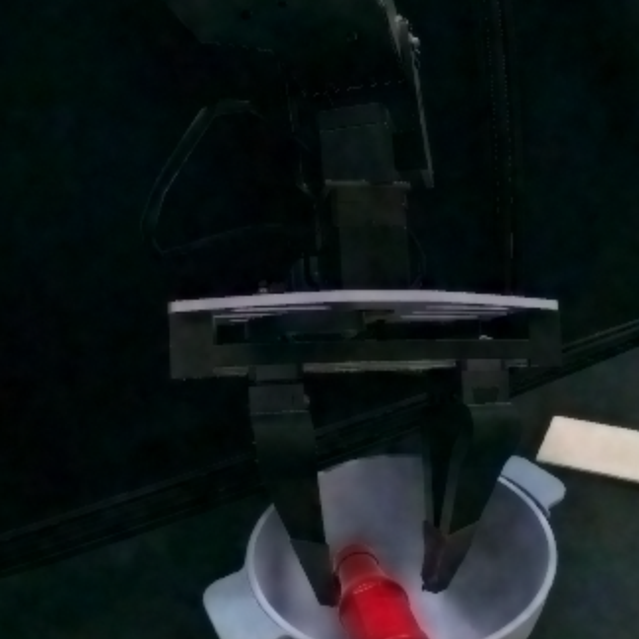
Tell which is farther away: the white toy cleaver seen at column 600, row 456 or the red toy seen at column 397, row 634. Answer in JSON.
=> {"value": "white toy cleaver"}
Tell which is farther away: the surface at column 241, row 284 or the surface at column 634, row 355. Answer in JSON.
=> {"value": "surface at column 634, row 355"}
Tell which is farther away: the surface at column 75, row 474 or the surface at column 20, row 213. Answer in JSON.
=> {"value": "surface at column 75, row 474"}
